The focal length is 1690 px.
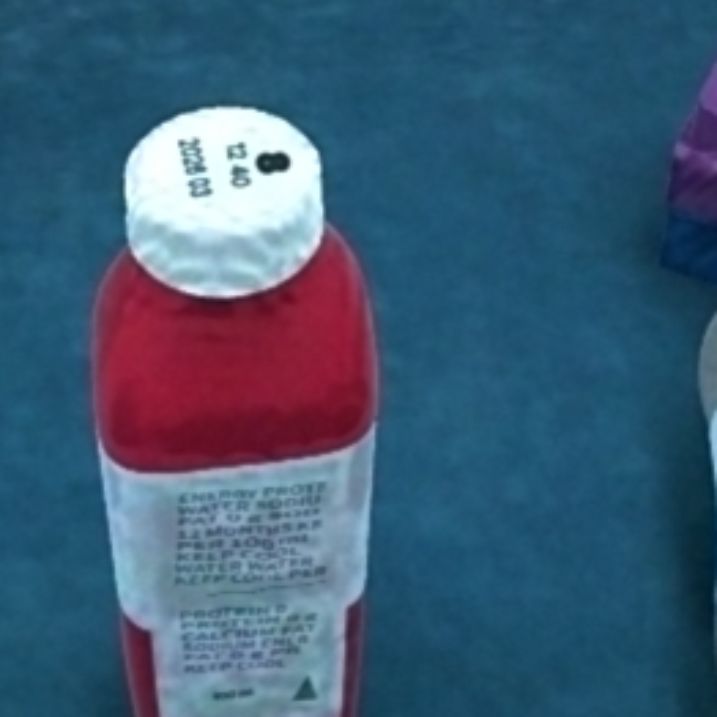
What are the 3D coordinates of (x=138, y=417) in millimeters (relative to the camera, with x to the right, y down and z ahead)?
(-45, 12, 348)

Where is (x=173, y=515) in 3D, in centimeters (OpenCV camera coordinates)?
(-4.0, 3.4, 36.6)

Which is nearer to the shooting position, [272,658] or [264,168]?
[264,168]

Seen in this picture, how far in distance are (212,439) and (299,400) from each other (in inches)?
0.79

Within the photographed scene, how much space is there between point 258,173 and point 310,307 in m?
0.031

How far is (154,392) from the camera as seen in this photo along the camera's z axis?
34.5 cm

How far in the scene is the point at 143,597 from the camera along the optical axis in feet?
1.271

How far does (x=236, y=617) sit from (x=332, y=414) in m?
0.066

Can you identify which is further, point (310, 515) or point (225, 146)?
point (310, 515)

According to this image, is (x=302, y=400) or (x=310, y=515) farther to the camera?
(x=310, y=515)

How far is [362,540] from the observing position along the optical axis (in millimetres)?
391

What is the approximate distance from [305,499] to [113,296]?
2.40 inches

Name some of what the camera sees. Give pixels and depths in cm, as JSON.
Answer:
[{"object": "red bottle", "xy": [206, 411], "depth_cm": 34.8}]

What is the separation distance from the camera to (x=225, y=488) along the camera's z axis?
1.190 ft

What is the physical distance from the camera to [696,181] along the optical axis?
0.563 metres

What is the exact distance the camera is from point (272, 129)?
1.118 feet

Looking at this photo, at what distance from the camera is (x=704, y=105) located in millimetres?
548

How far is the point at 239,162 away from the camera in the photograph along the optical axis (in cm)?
33.3
